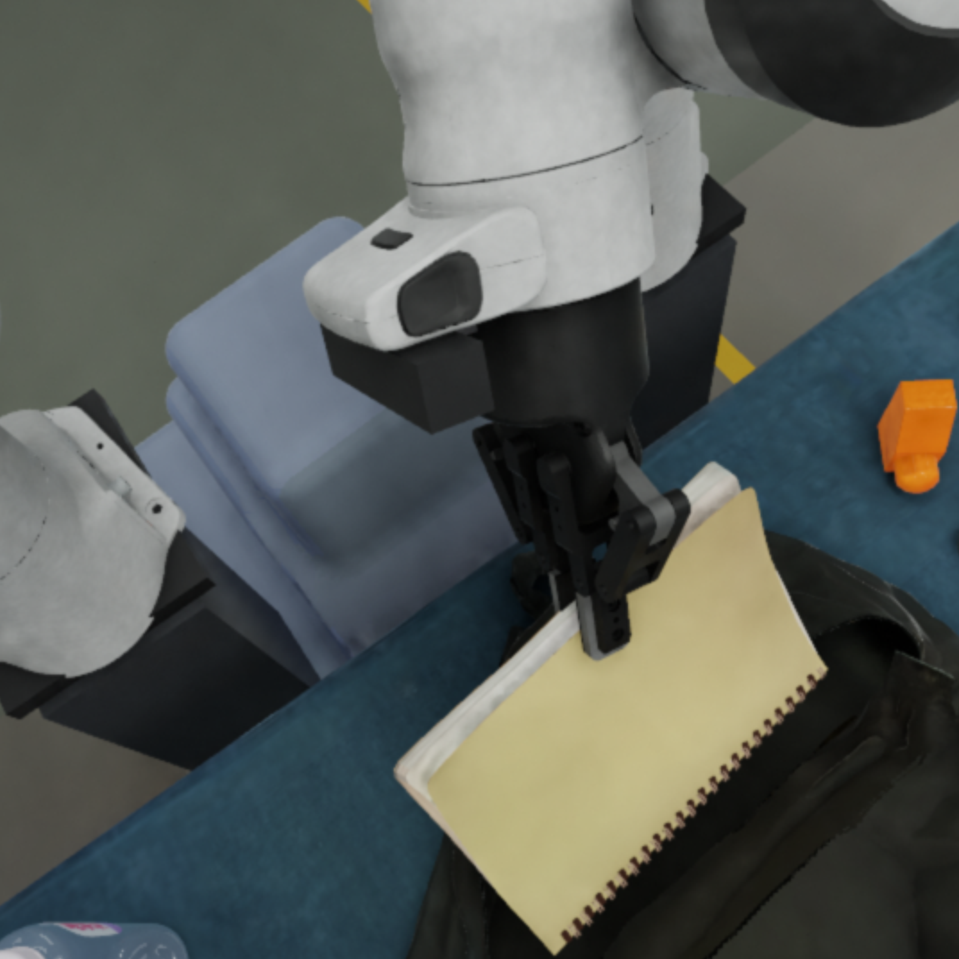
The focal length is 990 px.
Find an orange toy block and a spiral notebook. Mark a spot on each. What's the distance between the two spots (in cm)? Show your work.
Orange toy block: at (915, 457), depth ~ 65.8 cm
Spiral notebook: at (602, 763), depth ~ 47.9 cm
Gap across the image ~ 28.4 cm
Depth gap = 65.8 - 47.9 = 17.9 cm
Straight-line distance = sqrt(gap across the image**2 + depth gap**2) = sqrt(28.4**2 + 17.9**2) = 33.6 cm
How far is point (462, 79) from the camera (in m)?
0.318
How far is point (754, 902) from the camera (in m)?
0.476
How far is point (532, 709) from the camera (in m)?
0.446
